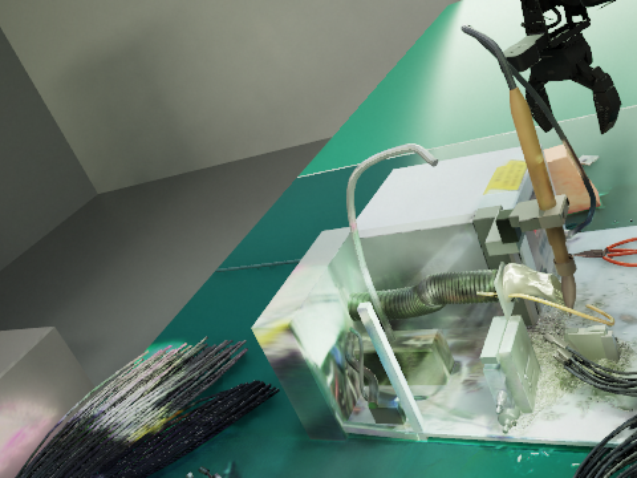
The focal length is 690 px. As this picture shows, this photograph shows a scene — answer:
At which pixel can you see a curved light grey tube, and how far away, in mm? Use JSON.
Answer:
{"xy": [352, 181], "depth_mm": 767}

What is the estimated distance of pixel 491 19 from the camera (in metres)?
2.38

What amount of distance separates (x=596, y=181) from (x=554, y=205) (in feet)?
1.69

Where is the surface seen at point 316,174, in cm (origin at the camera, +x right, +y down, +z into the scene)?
(-0.5, -16.1, 172.5)

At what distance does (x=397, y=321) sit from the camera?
97.0cm

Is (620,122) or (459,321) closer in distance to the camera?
(459,321)

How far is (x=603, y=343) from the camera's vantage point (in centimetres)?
76.1

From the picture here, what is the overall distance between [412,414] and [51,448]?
566mm

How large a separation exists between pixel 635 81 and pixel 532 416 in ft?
3.16

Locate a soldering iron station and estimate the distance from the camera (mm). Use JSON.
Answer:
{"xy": [502, 235], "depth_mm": 746}

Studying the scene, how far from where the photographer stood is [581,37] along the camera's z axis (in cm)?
111.2

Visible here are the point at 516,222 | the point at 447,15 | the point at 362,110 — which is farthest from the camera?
the point at 447,15

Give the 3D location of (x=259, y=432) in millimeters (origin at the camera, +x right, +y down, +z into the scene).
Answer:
(-80, 260, 927)

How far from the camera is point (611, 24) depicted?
1.83 m

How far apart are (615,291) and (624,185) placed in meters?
0.30

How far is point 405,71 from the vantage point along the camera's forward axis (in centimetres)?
224.7

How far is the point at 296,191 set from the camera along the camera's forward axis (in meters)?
1.68

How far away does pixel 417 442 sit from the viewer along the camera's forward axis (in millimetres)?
798

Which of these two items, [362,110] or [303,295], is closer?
[303,295]
